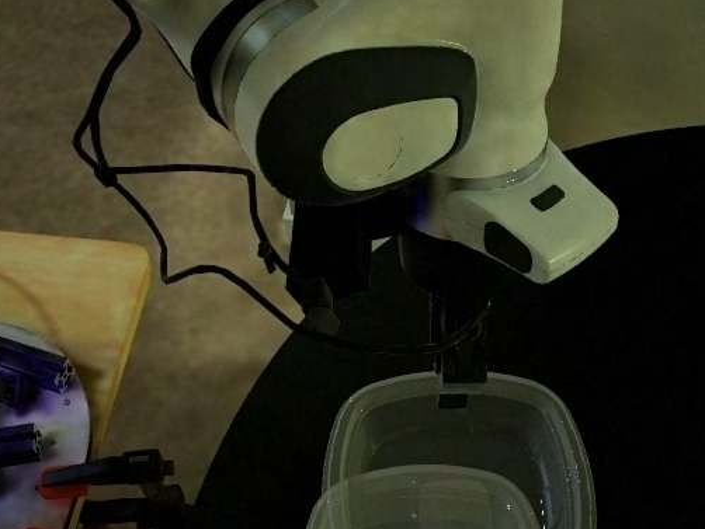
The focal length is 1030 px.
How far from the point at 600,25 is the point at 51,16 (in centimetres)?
138.7

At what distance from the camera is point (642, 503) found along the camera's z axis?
2.653 ft

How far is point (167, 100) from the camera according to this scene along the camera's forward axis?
2112 millimetres

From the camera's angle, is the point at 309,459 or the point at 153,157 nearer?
the point at 309,459

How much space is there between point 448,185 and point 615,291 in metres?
0.414

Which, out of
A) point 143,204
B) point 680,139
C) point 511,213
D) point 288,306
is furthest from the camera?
point 143,204

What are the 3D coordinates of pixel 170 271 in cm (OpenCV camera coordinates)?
(-33.1, 1.3, 187.4)

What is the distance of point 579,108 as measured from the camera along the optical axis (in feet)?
4.773

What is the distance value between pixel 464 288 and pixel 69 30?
6.050ft

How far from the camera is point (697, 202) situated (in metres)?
0.968

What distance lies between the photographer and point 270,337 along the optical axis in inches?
70.29

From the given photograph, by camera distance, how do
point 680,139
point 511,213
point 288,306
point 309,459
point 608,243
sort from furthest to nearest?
point 288,306 > point 680,139 > point 608,243 > point 309,459 > point 511,213

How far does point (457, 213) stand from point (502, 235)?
0.090 feet

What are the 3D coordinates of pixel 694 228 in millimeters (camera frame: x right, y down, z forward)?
(316, -34, 952)

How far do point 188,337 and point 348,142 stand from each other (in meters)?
1.361

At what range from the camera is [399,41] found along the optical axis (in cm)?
47.4

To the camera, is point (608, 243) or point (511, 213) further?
point (608, 243)

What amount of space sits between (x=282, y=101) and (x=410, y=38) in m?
0.067

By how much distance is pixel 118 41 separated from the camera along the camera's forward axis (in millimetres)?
2216

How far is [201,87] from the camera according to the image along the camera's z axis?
1.701ft

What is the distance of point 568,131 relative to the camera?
1497 millimetres

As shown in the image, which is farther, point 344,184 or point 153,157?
point 153,157

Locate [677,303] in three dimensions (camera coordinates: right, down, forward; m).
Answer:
(0.286, 0.035, 0.908)
